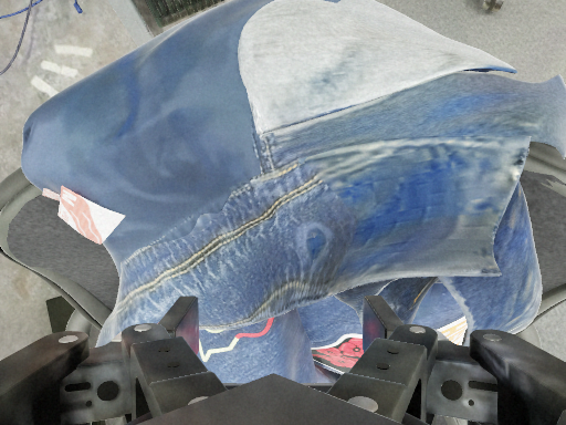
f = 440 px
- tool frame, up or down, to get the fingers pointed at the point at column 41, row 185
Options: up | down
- up
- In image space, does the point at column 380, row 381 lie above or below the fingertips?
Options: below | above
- below
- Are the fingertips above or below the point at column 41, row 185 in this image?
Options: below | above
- below
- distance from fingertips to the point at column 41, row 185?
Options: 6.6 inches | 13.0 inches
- 6.6 inches
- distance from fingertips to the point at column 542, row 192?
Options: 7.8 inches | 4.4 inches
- 7.8 inches
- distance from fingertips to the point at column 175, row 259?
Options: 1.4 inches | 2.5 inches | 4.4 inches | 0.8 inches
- 4.4 inches
